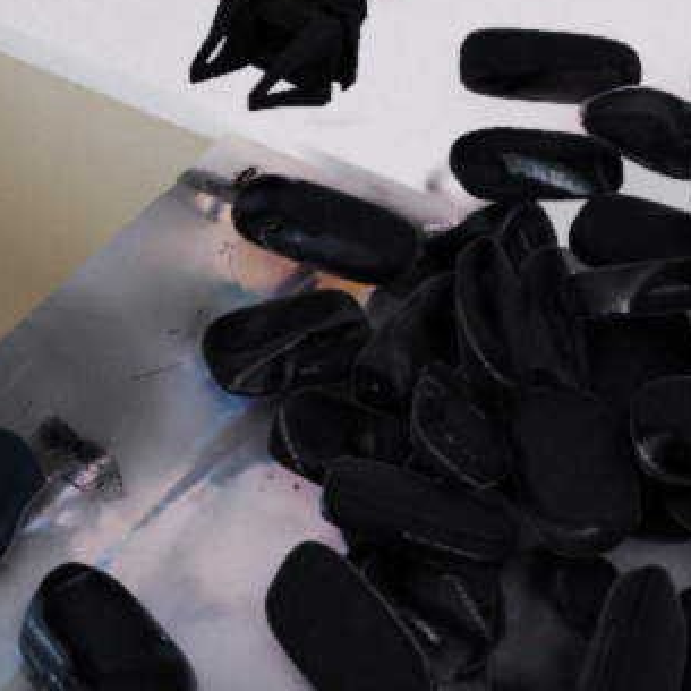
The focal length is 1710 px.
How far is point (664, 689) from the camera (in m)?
1.002
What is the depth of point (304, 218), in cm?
137.8
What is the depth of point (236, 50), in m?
1.278
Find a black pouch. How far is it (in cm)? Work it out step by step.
Location: (572, 497)
Edge pixels: (516, 485), (629, 454)
Apparent size = √((629 − 516)² + (485 − 454)²) = 117 px
Real size ≈ 8.1 cm
Distance from the camera = focal length × real size / apparent size = 1710 × 8.1 / 117 = 118.4 cm
